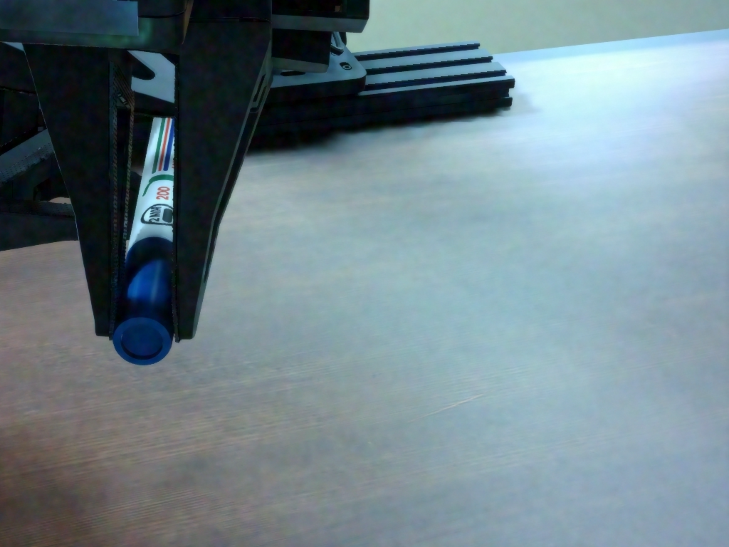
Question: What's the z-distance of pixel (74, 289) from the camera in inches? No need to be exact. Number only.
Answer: 28

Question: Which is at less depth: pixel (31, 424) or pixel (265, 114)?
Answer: pixel (31, 424)

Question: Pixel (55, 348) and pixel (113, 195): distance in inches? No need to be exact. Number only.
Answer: 14

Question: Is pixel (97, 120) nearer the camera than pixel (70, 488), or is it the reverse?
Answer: pixel (97, 120)

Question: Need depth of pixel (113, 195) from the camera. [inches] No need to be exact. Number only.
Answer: 13

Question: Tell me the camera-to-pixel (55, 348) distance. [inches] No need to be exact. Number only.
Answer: 26

